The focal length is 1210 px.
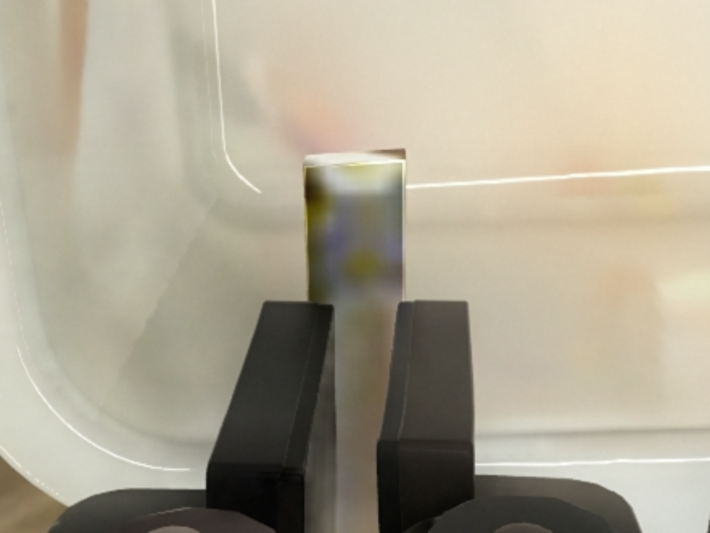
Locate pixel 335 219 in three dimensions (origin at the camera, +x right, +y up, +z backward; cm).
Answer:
(-0.2, 0.4, -11.3)

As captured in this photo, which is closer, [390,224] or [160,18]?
[390,224]

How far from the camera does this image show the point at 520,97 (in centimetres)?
24.6

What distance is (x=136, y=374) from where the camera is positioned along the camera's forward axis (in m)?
0.187

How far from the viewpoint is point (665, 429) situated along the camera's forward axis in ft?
0.572

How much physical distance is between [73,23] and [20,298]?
44 millimetres

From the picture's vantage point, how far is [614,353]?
195 millimetres

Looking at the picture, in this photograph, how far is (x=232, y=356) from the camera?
0.656 feet

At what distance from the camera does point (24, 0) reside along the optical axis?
0.165m

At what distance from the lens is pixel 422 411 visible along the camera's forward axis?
0.090 meters

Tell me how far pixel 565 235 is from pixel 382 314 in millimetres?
129

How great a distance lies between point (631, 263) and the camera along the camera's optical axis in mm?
226

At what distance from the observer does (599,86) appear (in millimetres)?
245

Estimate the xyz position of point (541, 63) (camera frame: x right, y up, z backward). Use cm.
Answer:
(3.8, 4.1, -24.4)

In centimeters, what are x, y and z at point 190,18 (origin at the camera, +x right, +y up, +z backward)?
(-3.2, 4.9, -23.9)

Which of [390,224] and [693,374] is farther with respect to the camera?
[693,374]

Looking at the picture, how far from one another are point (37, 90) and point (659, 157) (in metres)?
0.134

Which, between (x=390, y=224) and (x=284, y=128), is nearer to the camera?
(x=390, y=224)

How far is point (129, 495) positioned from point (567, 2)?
176mm

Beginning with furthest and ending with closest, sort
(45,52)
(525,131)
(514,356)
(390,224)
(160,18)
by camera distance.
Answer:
(525,131) > (160,18) > (514,356) > (45,52) > (390,224)

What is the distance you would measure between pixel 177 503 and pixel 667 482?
0.333 ft

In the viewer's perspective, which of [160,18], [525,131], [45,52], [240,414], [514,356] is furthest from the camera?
[525,131]

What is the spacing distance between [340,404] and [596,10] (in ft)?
0.479
